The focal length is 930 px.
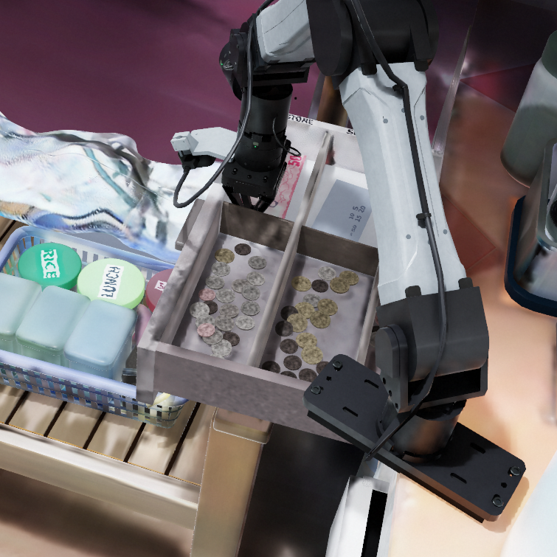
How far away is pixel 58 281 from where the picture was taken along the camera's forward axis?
4.441ft

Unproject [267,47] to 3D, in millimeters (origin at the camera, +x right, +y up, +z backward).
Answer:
(-12, 241, -966)

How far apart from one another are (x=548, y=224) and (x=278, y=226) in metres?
0.344

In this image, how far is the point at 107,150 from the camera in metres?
1.337

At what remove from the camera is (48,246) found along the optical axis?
1399mm

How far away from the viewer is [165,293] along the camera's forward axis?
1.024 metres

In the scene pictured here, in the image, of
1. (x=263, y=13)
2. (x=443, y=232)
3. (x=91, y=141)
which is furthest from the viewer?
(x=91, y=141)

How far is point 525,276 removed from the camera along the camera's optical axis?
0.975 metres

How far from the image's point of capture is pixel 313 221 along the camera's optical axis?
1225 millimetres

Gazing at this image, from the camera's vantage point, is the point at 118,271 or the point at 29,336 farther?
the point at 118,271

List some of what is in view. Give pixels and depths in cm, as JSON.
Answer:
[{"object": "loose coin", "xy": [307, 352], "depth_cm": 106.1}, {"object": "wooden coin drawer", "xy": [232, 377], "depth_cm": 96.4}, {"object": "blue-purple plastic basket", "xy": [122, 411], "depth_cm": 133.0}]

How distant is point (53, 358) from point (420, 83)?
719 millimetres

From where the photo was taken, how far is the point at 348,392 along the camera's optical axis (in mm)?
847

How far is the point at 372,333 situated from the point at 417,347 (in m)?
0.365

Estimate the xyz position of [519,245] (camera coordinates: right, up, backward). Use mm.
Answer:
(265, 36, -1018)

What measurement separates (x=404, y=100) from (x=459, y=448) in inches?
12.14

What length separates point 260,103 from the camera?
1.047 metres

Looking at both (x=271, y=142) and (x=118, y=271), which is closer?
(x=271, y=142)
